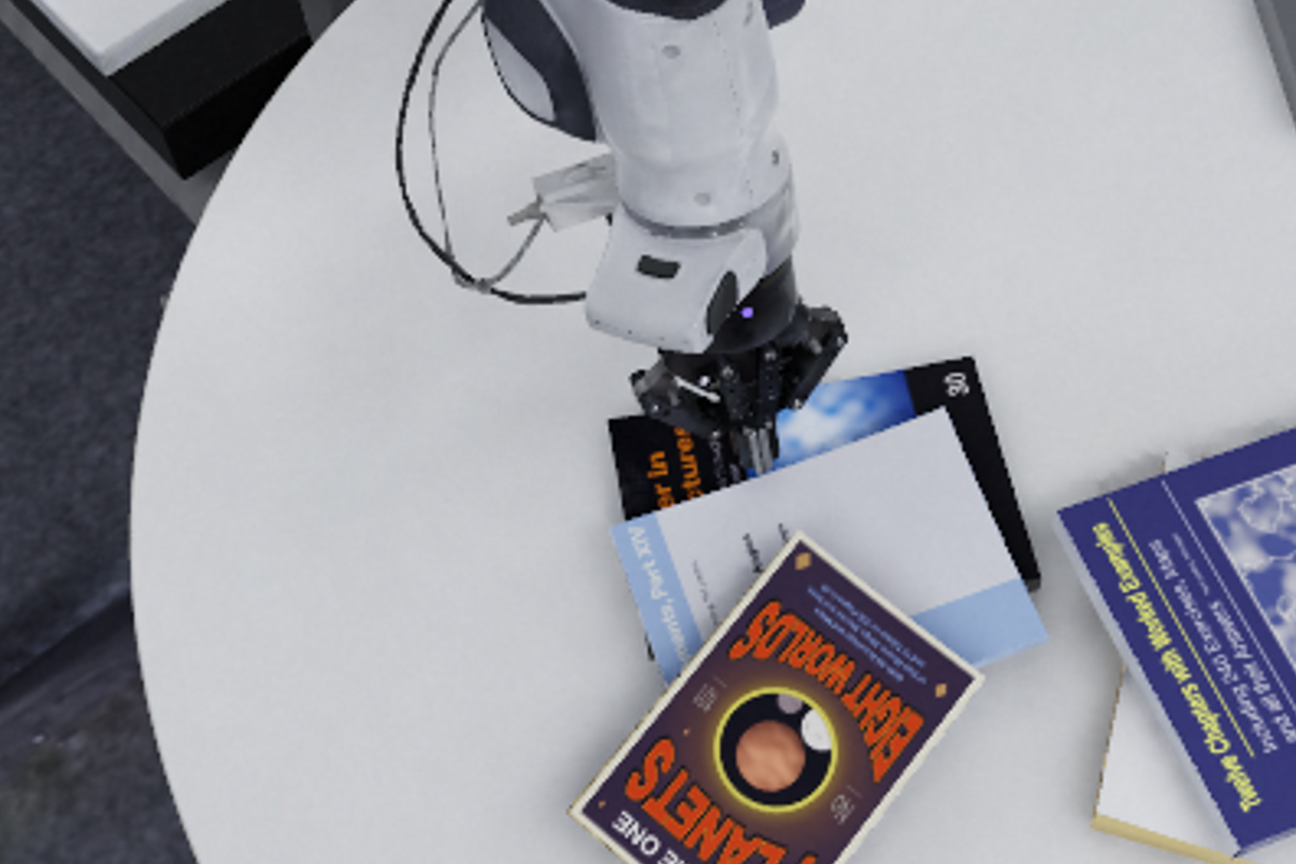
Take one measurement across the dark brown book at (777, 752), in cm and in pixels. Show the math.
Actual span ≈ 12.9 cm
Opposite edges: (677, 674), (871, 827)
Span in the image = √((871 − 677)² + (827 − 674)²) = 247 px
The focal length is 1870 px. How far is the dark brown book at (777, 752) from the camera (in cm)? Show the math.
Distance from the camera = focal length × actual span ÷ span in the image = 1870 × 12.9 ÷ 247 = 97.7 cm
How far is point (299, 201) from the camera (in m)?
1.287
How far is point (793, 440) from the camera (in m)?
1.127
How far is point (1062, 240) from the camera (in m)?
1.213
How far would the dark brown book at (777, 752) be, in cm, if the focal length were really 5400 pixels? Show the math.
Distance from the camera = focal length × actual span ÷ span in the image = 5400 × 12.9 ÷ 247 = 282.0 cm
